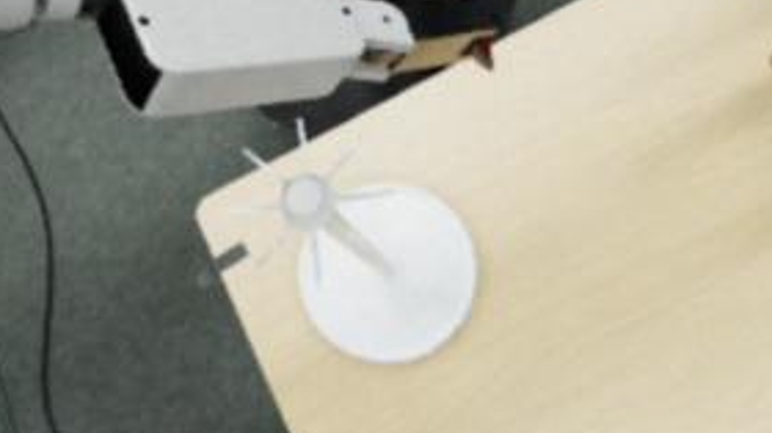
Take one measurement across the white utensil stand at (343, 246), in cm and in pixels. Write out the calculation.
Real size ≈ 17.8 cm
Edge pixels: (300, 291), (405, 182)
Size in the image = √((405 − 300)² + (291 − 182)²) = 151 px
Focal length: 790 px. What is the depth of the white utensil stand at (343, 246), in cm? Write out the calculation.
Depth = focal length × real size / size in the image = 790 × 17.8 / 151 = 93.1 cm
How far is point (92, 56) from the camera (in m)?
1.790
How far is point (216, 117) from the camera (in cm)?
169.8
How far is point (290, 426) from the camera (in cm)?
90.1
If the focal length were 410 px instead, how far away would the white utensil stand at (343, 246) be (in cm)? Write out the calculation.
Depth = focal length × real size / size in the image = 410 × 17.8 / 151 = 48.3 cm
